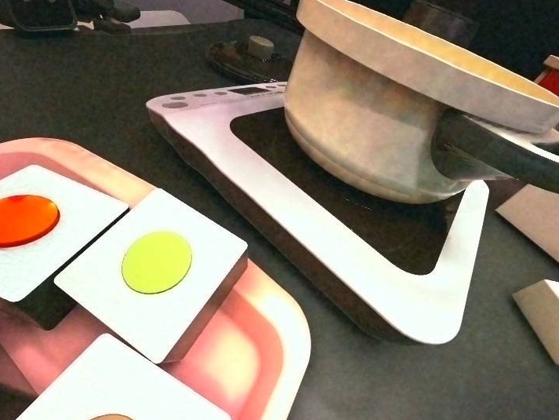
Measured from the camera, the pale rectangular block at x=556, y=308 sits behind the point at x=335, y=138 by 0.03 metres.
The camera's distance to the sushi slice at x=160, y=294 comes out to 0.07 metres.
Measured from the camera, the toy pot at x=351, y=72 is 0.08 metres away.
